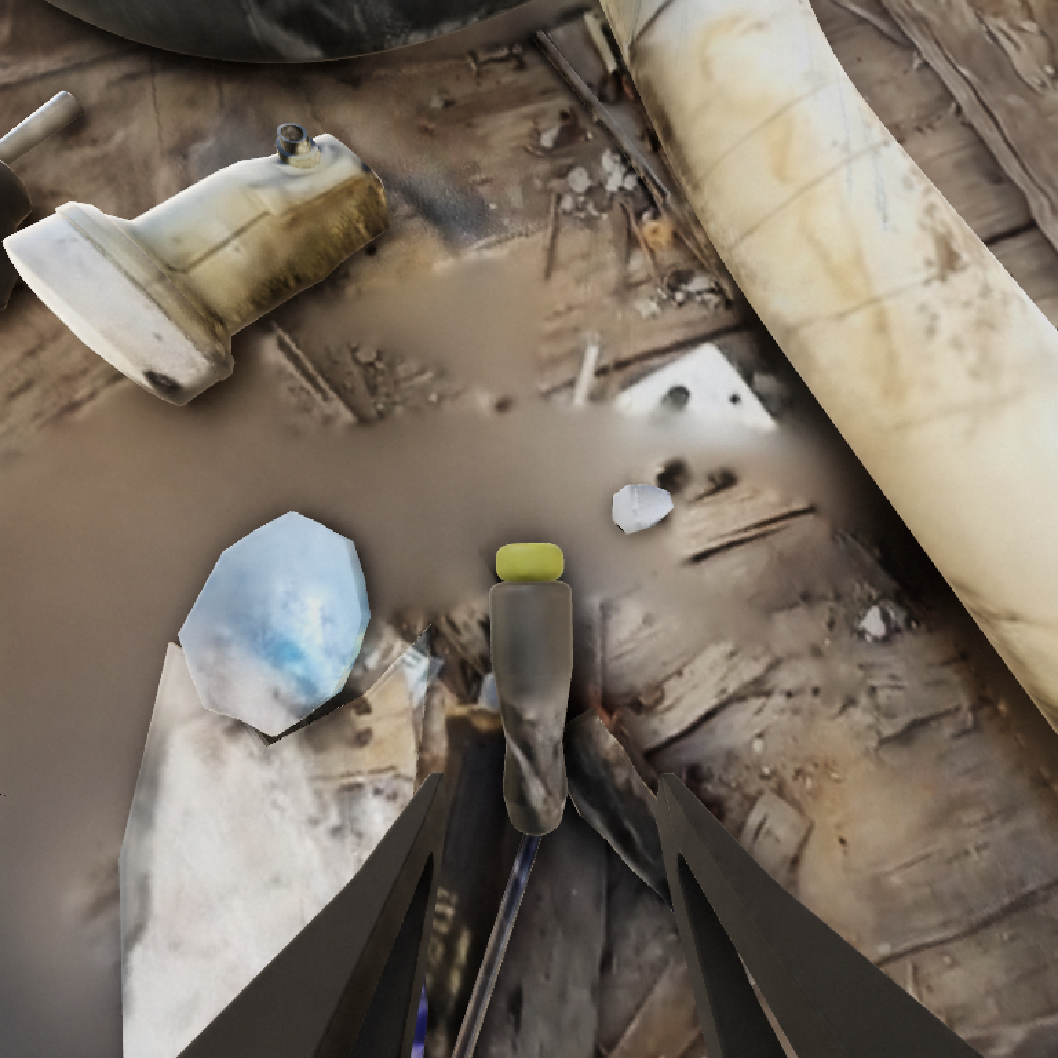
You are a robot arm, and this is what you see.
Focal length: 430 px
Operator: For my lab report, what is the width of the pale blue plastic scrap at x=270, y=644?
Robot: 60 millimetres
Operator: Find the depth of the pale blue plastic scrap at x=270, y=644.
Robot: 151 millimetres
